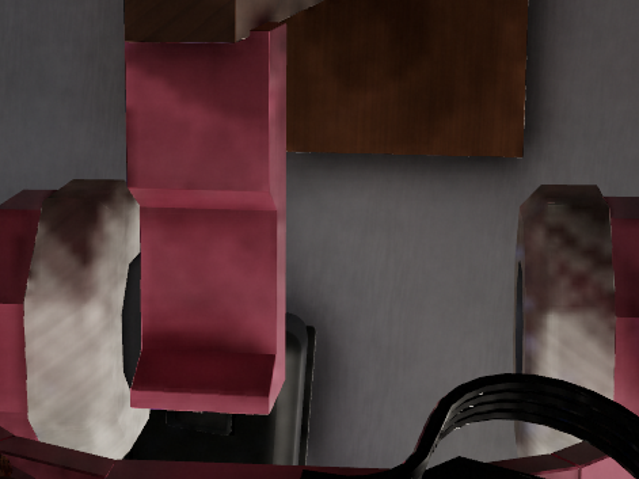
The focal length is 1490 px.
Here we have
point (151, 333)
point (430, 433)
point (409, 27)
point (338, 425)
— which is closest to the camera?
point (430, 433)

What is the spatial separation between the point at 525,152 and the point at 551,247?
0.147 meters

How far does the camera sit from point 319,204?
411mm

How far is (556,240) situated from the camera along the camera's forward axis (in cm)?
25.8

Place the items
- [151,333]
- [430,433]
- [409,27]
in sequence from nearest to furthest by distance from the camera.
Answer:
[430,433]
[151,333]
[409,27]

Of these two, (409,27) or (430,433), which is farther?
(409,27)

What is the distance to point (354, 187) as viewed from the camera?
0.409 m

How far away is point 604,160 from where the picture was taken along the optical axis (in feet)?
1.312

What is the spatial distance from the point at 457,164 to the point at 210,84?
0.630 feet

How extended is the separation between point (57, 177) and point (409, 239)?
10.0 centimetres

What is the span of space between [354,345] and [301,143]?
61mm

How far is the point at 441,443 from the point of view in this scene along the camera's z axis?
42.2 cm

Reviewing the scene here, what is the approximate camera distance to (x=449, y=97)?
0.389 metres

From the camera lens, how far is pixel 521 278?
0.272 m

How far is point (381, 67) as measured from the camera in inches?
15.31

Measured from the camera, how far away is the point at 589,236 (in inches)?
10.16

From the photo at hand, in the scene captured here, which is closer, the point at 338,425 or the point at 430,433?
the point at 430,433

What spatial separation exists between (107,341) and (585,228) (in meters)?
0.085

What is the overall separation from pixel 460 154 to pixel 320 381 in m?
0.079

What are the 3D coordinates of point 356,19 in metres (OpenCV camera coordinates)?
(0.010, -0.057, 0.387)

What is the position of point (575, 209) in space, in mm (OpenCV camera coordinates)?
(44, -5, 261)

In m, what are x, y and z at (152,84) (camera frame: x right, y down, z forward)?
(-0.025, -0.023, 0.221)
